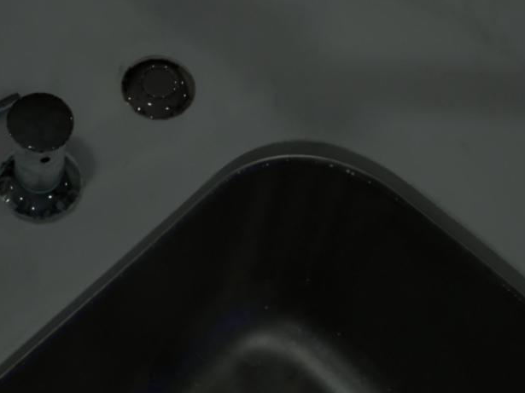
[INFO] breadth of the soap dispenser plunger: 3 centimetres
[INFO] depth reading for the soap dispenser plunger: 88 centimetres
